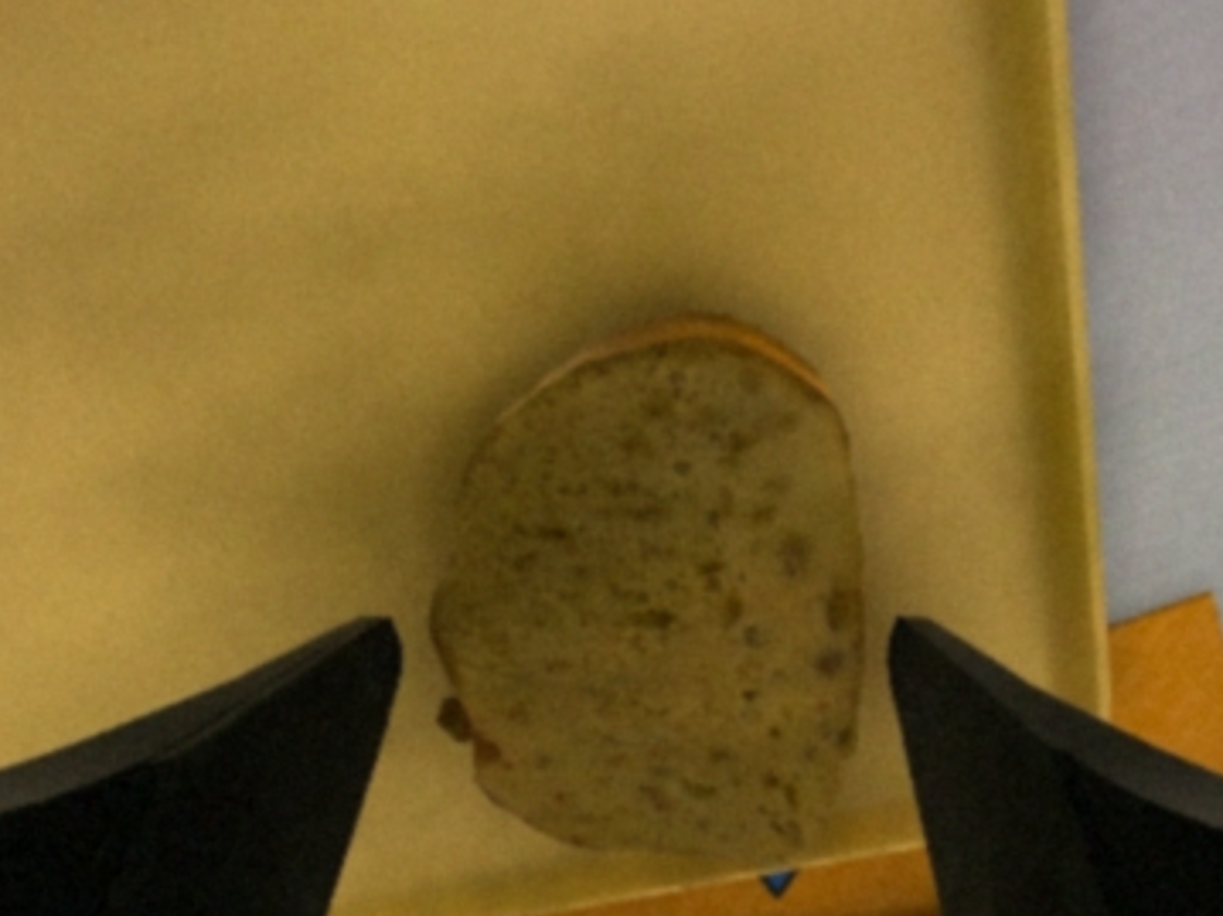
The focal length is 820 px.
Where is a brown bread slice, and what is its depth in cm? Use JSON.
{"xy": [563, 628], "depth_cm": 14.7}
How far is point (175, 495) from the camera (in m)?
0.159
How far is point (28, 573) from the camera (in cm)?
16.9
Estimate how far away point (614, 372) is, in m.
0.122
